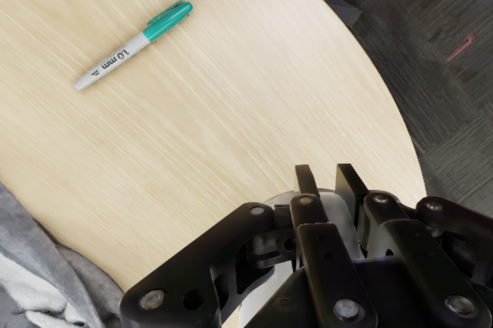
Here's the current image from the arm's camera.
Q1. To center the gripper on the marker pen located at (137, 46), go left or right? Tell me briefly.
A1. Easy: left.

Q2. Robot, how far forward along the gripper's axis is the marker pen located at (137, 46) from your fingertips? Round it. Tell me briefly.
A2. 18cm along the approach axis.

Q3. Gripper-frame vertical error to the marker pen located at (137, 46)? Round it. Tell me briefly.
A3. Move 6cm up.

